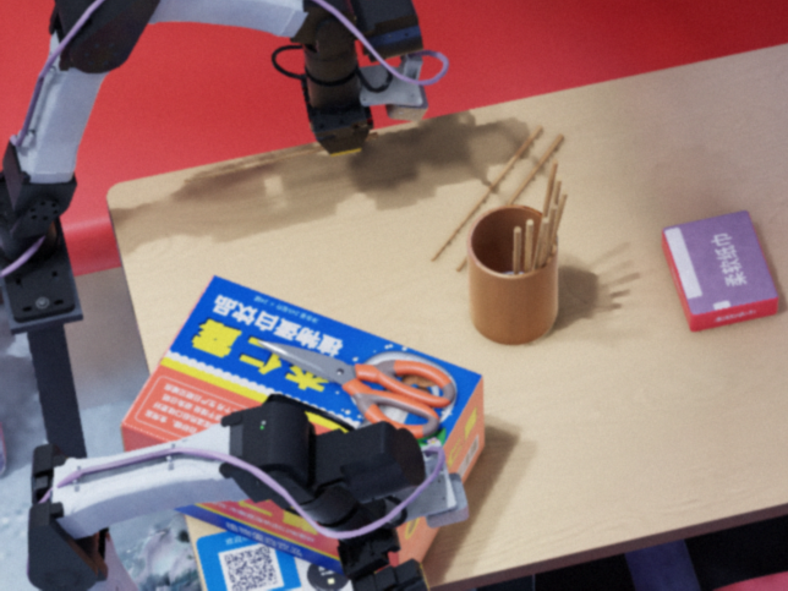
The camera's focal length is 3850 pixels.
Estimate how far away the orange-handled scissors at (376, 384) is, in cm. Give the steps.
True span ≈ 20.8 cm
Edges: (259, 344), (440, 407)
Span in pixels = √((440 - 259)² + (407 - 344)²) = 192 px
Depth = focal length × true span / span in pixels = 3850 × 20.8 / 192 = 417.1 cm
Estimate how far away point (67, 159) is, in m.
4.155
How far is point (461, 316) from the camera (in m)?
4.287
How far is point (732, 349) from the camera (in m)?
4.279
